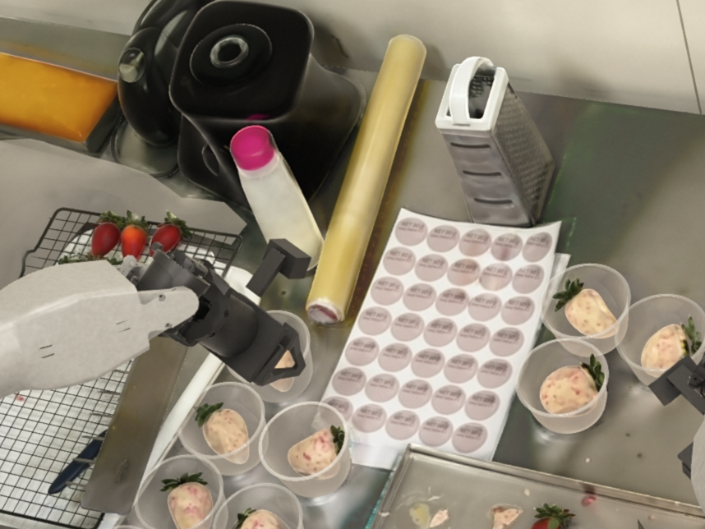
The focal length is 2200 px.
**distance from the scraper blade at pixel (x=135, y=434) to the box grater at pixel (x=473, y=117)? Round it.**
Approx. 0.5 m.

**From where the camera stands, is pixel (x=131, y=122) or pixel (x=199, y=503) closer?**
Pixel (x=199, y=503).

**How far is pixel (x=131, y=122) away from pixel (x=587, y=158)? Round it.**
Approx. 0.6 m.

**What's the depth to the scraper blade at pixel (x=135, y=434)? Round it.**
Approx. 2.4 m.

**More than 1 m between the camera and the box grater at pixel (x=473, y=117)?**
Yes.

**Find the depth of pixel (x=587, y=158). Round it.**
Approx. 2.5 m.

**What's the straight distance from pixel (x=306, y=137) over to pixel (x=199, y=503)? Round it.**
Approx. 0.5 m.

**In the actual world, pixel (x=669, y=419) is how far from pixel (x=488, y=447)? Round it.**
Approx. 0.2 m.

